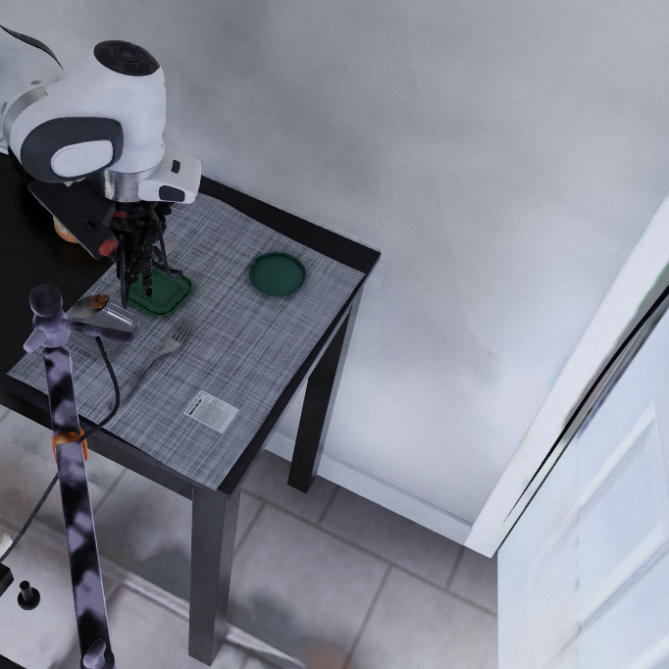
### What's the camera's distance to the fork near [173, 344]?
4.2 ft

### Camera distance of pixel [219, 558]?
4.4 ft

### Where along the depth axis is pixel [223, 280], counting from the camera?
4.5 ft

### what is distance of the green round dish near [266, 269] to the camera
4.5 ft

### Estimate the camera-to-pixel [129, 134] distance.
3.2 ft

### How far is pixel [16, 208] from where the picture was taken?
4.6 ft

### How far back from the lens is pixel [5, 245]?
4.4 ft

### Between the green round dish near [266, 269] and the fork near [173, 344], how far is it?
0.7 ft

